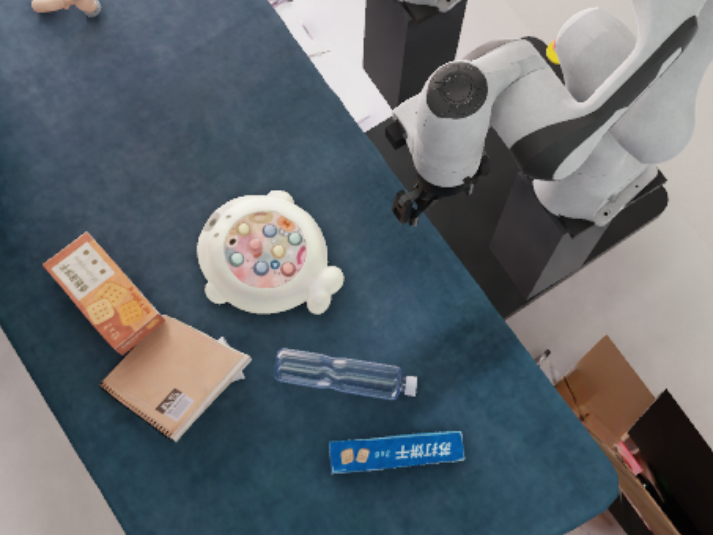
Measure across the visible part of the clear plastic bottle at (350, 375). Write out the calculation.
Actual size ~ 21.4 cm
Edge pixels: (275, 363), (405, 385)
Apparent size = sqrt((405 - 275)**2 + (385 - 363)**2) = 132 px
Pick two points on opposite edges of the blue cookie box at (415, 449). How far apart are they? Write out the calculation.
Actual size ~ 21.1 cm
Edge pixels: (330, 457), (462, 445)
Apparent size = sqrt((462 - 330)**2 + (457 - 445)**2) = 133 px
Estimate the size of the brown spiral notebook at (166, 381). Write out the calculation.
Actual size ~ 17.0 cm
Edge pixels: (136, 415), (209, 335)
Apparent size = sqrt((209 - 136)**2 + (415 - 335)**2) = 108 px
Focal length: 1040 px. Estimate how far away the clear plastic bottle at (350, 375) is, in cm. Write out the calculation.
Distance from the camera = focal length * actual size / apparent size = 1040 * 21.4 / 132 = 168.6 cm
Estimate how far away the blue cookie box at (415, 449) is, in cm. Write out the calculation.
Distance from the camera = focal length * actual size / apparent size = 1040 * 21.1 / 133 = 165.0 cm
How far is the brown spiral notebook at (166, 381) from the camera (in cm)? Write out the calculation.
Distance from the camera = focal length * actual size / apparent size = 1040 * 17.0 / 108 = 163.7 cm
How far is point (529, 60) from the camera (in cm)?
122.7
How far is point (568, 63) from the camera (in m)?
1.513
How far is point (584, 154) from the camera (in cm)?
122.7
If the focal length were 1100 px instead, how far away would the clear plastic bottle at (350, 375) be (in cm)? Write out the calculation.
Distance from the camera = focal length * actual size / apparent size = 1100 * 21.4 / 132 = 178.3 cm
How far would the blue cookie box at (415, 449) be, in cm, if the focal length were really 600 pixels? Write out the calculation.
Distance from the camera = focal length * actual size / apparent size = 600 * 21.1 / 133 = 95.2 cm
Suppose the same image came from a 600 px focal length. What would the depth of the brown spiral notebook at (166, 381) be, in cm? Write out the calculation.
Distance from the camera = focal length * actual size / apparent size = 600 * 17.0 / 108 = 94.4 cm
